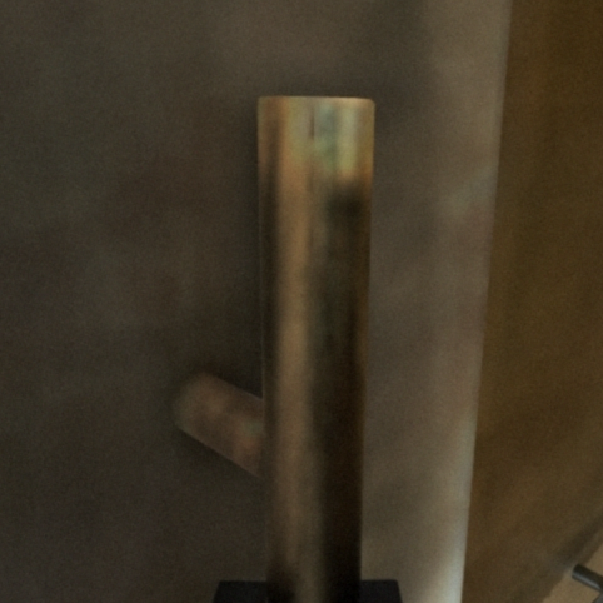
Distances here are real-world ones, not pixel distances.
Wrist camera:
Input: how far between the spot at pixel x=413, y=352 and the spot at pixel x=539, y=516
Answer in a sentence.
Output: As the crow flies, the spot at pixel x=413, y=352 to the spot at pixel x=539, y=516 is 25.8 cm.
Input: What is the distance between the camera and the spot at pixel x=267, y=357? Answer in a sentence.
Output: The spot at pixel x=267, y=357 lies at roughly 7.4 cm from the camera.
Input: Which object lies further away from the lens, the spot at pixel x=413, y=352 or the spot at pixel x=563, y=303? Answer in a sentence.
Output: Between the spot at pixel x=563, y=303 and the spot at pixel x=413, y=352, the one that lies farther from the camera is the spot at pixel x=563, y=303.
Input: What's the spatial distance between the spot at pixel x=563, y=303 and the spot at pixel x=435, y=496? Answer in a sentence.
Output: The spot at pixel x=563, y=303 and the spot at pixel x=435, y=496 are 18.8 cm apart.
